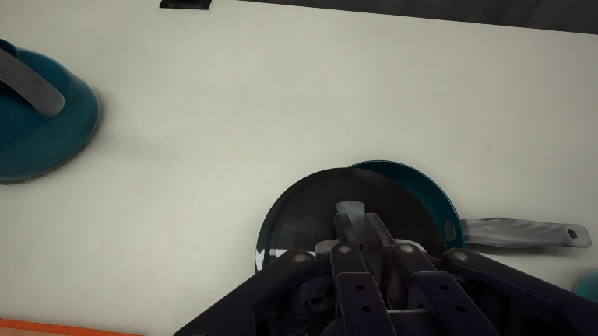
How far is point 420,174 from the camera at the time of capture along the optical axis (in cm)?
23.8

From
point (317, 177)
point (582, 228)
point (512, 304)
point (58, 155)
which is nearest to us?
point (512, 304)

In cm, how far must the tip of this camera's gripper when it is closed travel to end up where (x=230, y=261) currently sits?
12.1

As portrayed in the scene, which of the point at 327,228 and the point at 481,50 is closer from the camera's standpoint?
the point at 327,228

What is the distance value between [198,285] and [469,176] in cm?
25.3

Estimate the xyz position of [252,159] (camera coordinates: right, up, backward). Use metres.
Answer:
(-0.044, 0.008, -0.279)

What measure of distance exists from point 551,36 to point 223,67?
1.278 ft

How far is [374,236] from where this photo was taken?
0.452ft

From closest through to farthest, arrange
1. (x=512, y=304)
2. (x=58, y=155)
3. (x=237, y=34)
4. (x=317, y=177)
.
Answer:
(x=512, y=304) < (x=317, y=177) < (x=58, y=155) < (x=237, y=34)

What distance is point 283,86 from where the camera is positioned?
1.045ft

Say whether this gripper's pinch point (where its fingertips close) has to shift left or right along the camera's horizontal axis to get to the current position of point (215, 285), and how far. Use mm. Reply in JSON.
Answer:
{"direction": "left", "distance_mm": 96}

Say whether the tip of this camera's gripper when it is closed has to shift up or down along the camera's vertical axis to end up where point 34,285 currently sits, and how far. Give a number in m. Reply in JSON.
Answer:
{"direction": "down", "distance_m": 0.058}

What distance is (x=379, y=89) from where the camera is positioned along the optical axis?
0.317m

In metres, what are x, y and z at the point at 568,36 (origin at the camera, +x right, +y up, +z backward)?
(0.321, 0.157, -0.352)

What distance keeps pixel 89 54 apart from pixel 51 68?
98mm

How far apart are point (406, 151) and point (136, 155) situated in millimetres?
258

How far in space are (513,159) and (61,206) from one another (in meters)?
0.413

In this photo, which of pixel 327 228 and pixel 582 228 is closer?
pixel 327 228

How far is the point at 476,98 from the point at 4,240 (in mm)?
457

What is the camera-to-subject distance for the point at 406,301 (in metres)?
0.117

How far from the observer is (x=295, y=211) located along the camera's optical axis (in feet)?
0.580

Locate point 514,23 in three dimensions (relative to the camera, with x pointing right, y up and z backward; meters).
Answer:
(0.337, 0.226, -0.461)

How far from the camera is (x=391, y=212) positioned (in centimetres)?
17.6

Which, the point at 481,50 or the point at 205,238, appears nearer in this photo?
the point at 205,238

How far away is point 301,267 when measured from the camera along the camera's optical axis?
0.106 meters

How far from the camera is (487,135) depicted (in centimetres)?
29.0

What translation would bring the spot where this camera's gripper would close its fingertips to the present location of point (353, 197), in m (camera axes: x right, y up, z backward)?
(0.002, 0.015, -0.016)
